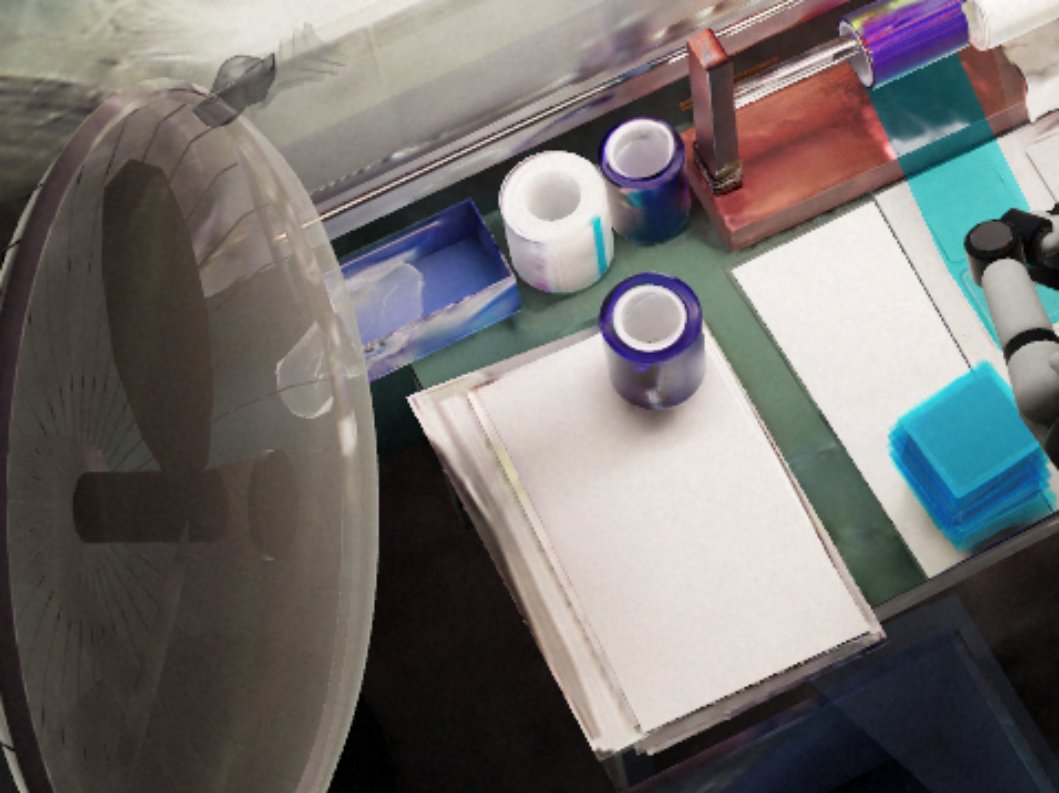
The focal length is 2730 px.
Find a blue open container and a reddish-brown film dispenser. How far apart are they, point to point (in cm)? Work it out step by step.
Blue open container: pixel (413, 295), depth ≈ 339.0 cm
Reddish-brown film dispenser: pixel (971, 78), depth ≈ 352.9 cm
Difference in the image plane ≈ 76.6 cm
Depth difference = 352.9 - 339.0 = 13.9 cm
Distance = √(difference in the image plane² + depth difference²) = √(76.6² + 13.9²) = 77.9 cm
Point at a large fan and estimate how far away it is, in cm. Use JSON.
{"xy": [238, 437], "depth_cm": 279.0}
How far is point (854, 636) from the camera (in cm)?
320.1
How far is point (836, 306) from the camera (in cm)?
344.7
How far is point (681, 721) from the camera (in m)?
3.19
